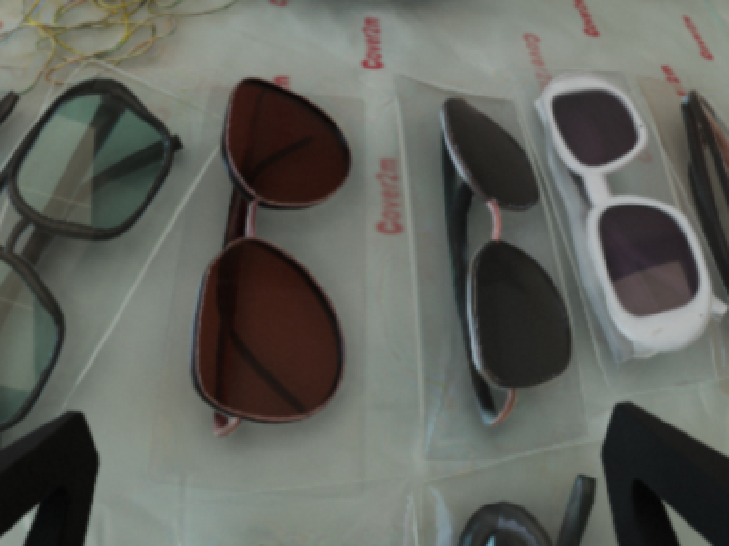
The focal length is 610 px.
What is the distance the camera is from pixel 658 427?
0.092m

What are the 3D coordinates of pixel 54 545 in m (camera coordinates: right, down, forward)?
(-0.053, 0.049, 0.091)

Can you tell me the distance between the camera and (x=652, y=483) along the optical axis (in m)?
0.090

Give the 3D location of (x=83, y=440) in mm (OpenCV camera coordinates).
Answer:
(-52, 33, 105)

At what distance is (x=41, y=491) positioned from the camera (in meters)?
0.087

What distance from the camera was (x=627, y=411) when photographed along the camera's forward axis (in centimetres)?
10.1

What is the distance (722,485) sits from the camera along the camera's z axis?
71 millimetres

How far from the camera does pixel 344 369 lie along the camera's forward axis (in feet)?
0.689

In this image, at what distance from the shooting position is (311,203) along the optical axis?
0.731 ft

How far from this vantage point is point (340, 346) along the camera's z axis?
21.4cm

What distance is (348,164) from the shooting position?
0.246 m
